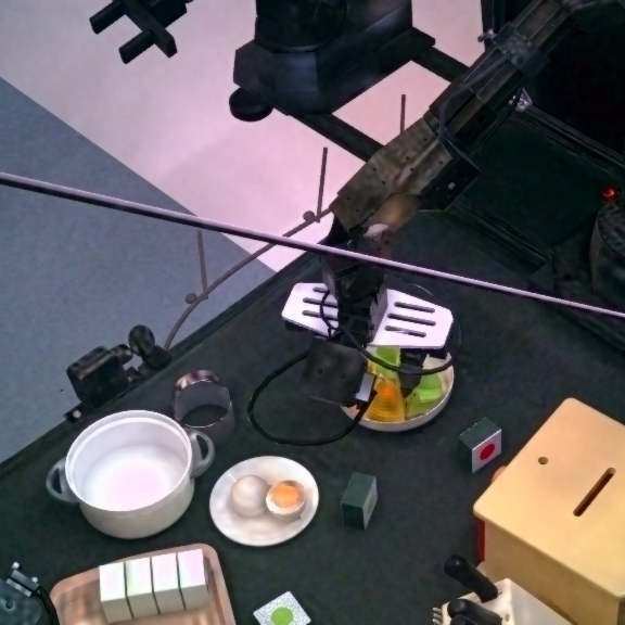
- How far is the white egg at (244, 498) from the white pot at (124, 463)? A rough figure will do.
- ~14 cm.
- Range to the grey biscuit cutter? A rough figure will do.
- ~144 cm.
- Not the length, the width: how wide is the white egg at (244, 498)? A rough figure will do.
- ~3 cm.
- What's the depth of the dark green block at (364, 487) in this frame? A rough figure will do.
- ~133 cm.
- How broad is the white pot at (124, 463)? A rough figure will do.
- ~12 cm.
